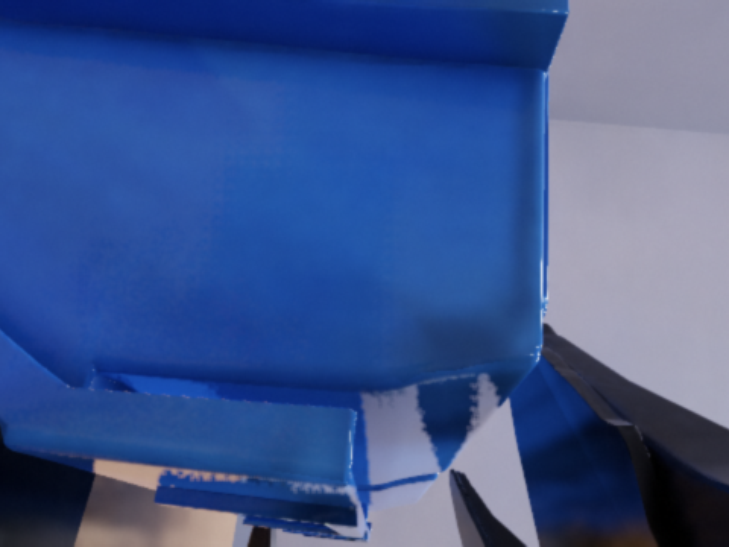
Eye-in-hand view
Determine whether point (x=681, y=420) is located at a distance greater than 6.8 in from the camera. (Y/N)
N.
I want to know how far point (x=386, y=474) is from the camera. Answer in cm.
18 cm.
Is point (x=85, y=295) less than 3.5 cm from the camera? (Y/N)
N.
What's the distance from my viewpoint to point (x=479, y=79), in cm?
10 cm.
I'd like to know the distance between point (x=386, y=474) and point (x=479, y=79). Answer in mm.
111 mm.
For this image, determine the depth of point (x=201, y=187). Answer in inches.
4 in.
